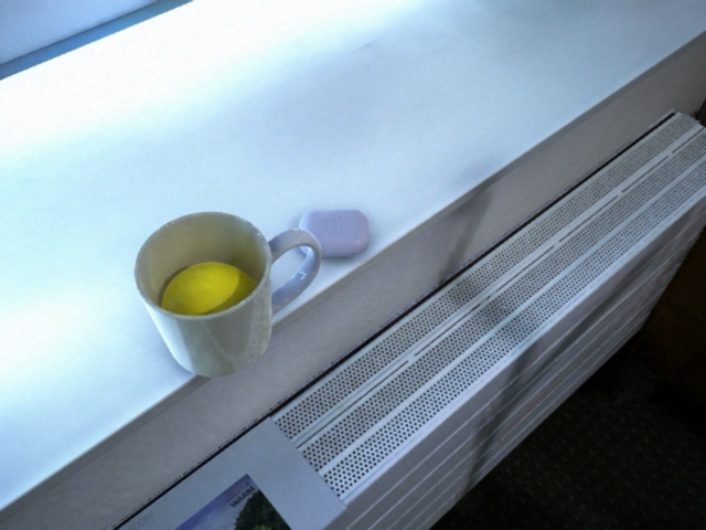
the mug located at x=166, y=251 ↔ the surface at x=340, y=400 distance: 27.7 centimetres
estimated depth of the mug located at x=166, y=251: 48.5 centimetres
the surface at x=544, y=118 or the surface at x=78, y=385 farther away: the surface at x=544, y=118
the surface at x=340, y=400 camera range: 68.6 centimetres
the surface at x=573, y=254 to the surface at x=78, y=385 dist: 56.8 centimetres
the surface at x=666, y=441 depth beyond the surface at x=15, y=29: 64.7 centimetres
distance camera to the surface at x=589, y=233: 83.2 centimetres
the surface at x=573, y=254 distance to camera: 80.9 centimetres
